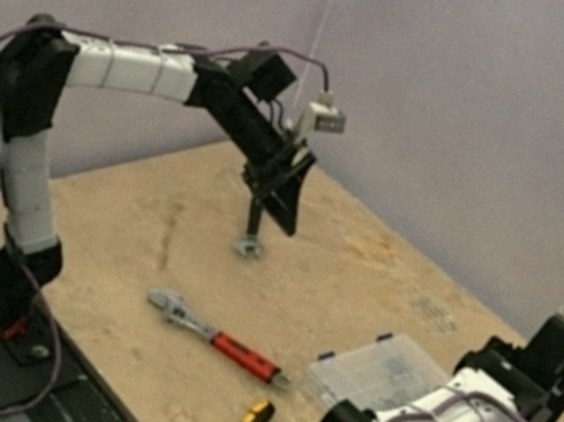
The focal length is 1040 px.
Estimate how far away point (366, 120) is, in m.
1.945
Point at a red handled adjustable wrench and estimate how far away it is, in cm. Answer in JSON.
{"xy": [227, 343], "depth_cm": 150.0}
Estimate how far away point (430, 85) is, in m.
1.818
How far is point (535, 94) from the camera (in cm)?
165.9
